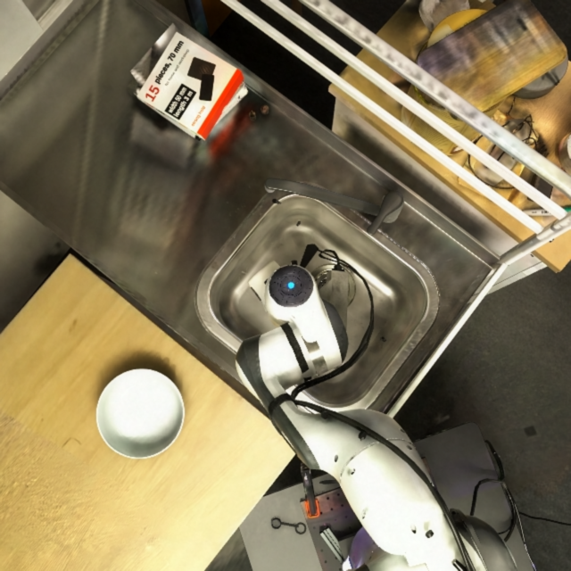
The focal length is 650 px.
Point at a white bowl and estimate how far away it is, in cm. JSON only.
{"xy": [143, 409], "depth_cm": 134.9}
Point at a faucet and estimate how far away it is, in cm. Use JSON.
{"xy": [268, 187], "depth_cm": 128.5}
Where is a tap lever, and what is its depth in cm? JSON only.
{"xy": [389, 203], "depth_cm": 131.0}
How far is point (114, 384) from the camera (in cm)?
131.5
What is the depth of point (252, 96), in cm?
146.3
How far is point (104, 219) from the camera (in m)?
1.424
